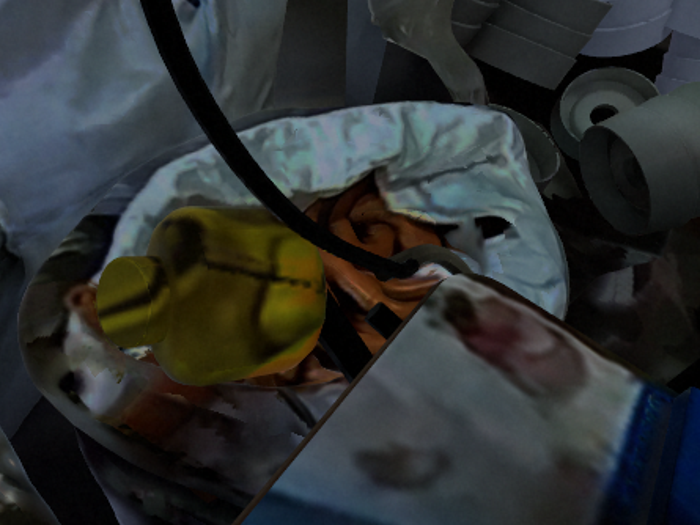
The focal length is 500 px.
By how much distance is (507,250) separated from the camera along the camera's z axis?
424 millimetres

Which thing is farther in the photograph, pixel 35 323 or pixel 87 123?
pixel 87 123

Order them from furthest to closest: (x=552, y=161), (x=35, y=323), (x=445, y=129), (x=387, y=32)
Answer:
(x=552, y=161) > (x=387, y=32) > (x=445, y=129) > (x=35, y=323)

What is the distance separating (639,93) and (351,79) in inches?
19.44

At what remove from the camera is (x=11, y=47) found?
416 millimetres

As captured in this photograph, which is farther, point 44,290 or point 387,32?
point 387,32

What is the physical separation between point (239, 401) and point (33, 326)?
12.9 centimetres

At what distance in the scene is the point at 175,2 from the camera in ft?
1.45

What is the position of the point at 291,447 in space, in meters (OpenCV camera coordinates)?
(-0.037, 0.113, 0.313)

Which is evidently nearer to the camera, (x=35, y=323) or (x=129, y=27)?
(x=35, y=323)

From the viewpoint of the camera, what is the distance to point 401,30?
615 millimetres

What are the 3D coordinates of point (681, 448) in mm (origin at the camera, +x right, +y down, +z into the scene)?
(81, 45, 134)

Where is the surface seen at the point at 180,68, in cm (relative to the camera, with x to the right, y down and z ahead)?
(-2.9, -3.4, 8.2)

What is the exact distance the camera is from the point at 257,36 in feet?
1.67

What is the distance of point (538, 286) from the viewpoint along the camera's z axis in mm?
410

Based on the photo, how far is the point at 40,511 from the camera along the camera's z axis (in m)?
0.36

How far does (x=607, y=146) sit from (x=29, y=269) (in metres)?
0.77

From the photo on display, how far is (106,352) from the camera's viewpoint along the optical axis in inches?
11.27

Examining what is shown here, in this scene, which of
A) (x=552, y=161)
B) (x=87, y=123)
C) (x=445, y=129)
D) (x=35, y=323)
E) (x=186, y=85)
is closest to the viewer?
(x=186, y=85)

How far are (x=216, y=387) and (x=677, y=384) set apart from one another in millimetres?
686

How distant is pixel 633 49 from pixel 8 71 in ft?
2.79

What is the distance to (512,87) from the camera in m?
1.03

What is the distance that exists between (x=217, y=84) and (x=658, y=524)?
46.4cm
